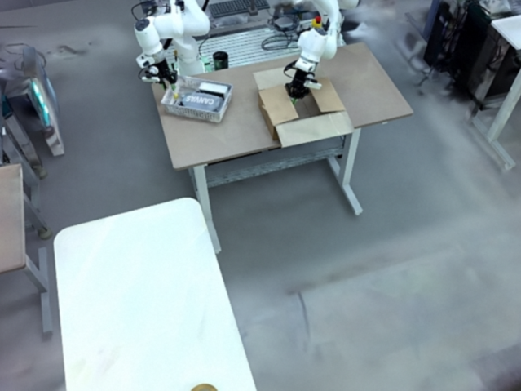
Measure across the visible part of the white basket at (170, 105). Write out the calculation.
True size: about 30.3 cm
Edge pixels: (165, 92), (228, 104)
Size in pixels = sqrt((228 - 165)^2 + (104 - 92)^2) = 64 px
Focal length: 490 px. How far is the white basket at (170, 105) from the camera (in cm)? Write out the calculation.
Depth = focal length * true size / size in pixels = 490 * 30.3 / 64 = 232.0 cm
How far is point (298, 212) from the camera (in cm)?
312.6
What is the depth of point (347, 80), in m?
2.532
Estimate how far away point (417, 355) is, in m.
2.588
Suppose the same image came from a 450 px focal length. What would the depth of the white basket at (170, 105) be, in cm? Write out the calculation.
Depth = focal length * true size / size in pixels = 450 * 30.3 / 64 = 213.0 cm
